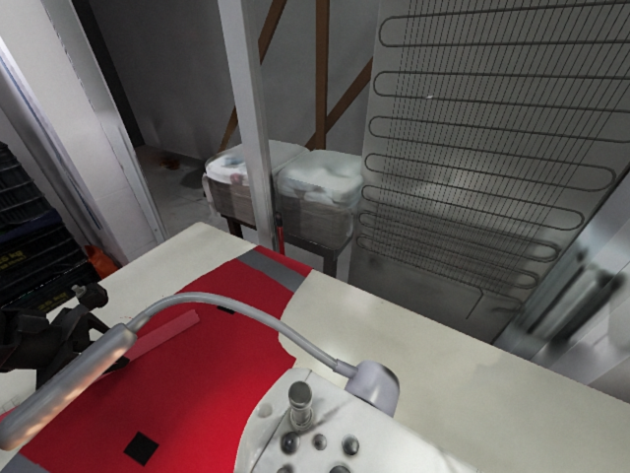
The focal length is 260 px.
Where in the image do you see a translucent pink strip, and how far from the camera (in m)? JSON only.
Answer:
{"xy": [153, 338], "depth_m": 0.455}

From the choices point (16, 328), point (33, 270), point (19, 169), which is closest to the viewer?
point (16, 328)

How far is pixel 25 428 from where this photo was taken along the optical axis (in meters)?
0.151

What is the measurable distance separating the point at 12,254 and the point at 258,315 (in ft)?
4.840

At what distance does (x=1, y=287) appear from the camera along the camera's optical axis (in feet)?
3.368

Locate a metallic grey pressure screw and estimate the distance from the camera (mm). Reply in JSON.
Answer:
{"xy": [301, 406], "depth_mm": 149}

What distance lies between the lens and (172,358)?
0.432 metres

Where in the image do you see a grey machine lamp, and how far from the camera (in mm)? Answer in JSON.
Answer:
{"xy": [55, 393], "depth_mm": 162}

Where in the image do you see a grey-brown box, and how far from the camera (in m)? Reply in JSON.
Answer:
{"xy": [245, 211], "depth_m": 0.958}

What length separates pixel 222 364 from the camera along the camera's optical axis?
0.426 m

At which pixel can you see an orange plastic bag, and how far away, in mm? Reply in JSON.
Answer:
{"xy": [97, 256], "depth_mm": 1277}

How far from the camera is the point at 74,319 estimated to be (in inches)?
13.49

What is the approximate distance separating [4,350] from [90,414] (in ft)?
0.509

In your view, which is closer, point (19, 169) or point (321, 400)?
point (321, 400)

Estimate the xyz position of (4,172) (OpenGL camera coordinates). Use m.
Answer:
(-1.200, 0.240, -0.941)

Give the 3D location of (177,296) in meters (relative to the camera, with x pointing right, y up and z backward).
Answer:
(-0.116, -0.050, -0.210)

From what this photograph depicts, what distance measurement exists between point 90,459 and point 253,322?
0.271m

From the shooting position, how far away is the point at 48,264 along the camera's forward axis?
1.144m

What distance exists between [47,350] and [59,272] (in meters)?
1.238

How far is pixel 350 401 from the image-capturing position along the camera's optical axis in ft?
0.616

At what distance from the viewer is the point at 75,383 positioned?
16.7 centimetres
